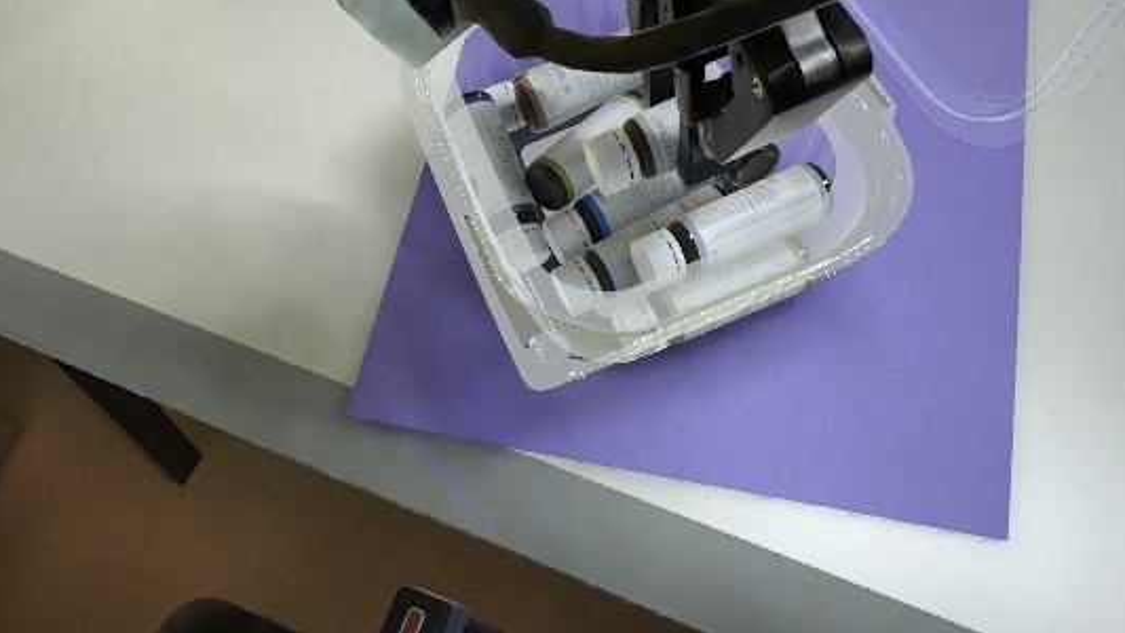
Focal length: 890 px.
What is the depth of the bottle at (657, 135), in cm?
31.0
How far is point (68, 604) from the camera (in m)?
1.13
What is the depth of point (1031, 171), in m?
0.38
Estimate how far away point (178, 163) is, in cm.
44.7
